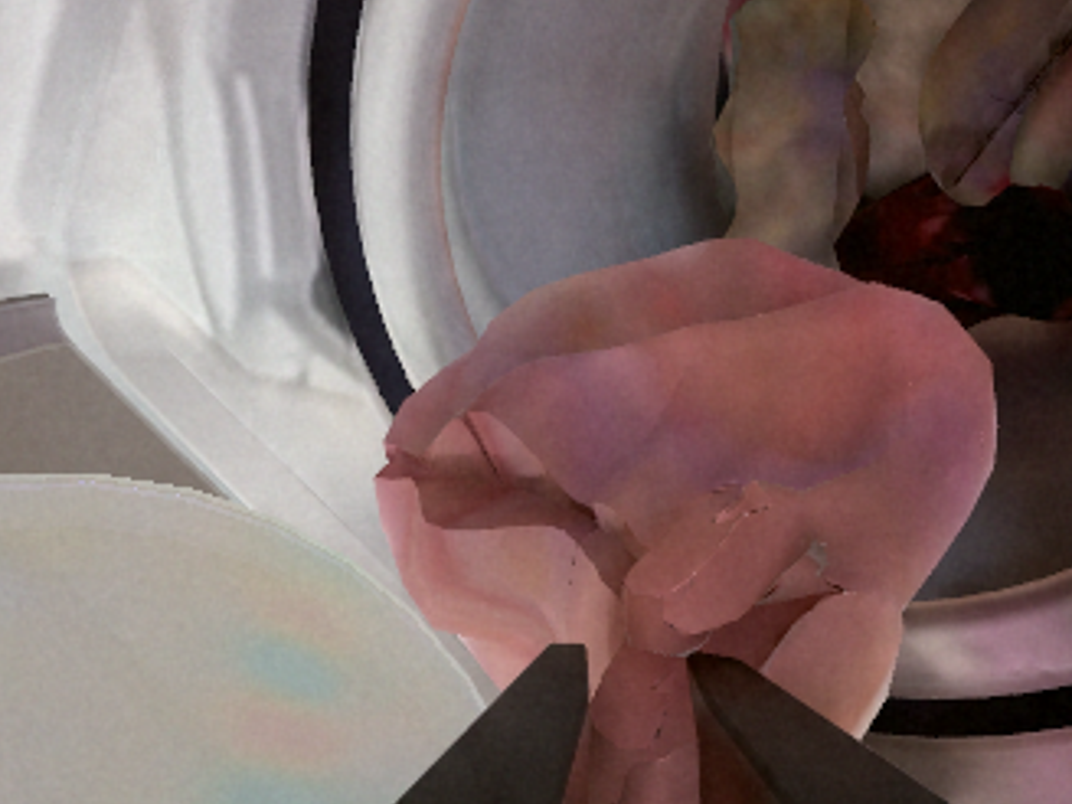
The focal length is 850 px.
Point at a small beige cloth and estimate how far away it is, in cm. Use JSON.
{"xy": [782, 135], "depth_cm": 34.4}
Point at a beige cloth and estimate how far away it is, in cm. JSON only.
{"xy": [1037, 73], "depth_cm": 31.2}
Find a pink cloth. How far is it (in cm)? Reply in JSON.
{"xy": [593, 406], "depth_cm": 12.3}
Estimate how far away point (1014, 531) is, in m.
0.227
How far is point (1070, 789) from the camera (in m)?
0.157
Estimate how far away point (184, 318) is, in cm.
19.9
